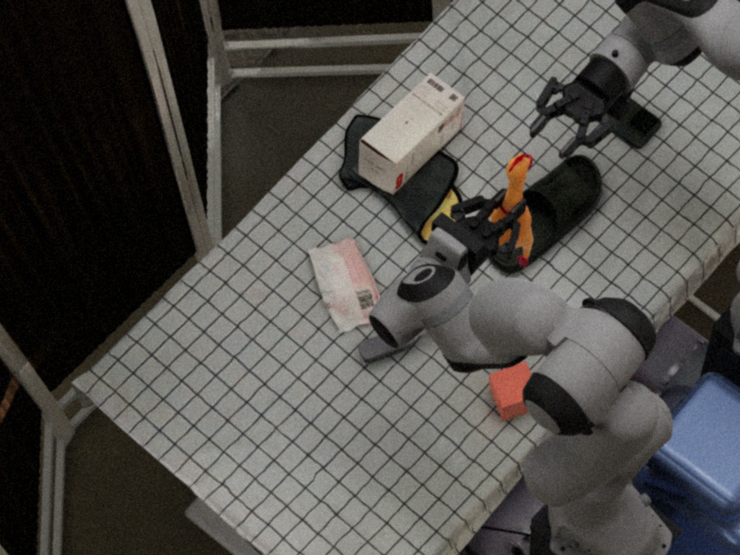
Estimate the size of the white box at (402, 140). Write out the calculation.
Physical size ~ 22.9 cm
Opposite edges: (365, 178), (454, 90)
Size in the image = sqrt((454 - 365)**2 + (178 - 90)**2) = 125 px
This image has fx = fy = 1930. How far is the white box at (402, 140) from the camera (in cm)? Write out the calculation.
Distance from the camera = focal length * physical size / size in the image = 1930 * 22.9 / 125 = 353.6 cm
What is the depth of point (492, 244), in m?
3.16
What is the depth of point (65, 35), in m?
3.15
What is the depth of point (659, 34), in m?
3.13
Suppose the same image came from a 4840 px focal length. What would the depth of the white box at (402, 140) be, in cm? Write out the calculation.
Distance from the camera = focal length * physical size / size in the image = 4840 * 22.9 / 125 = 886.7 cm
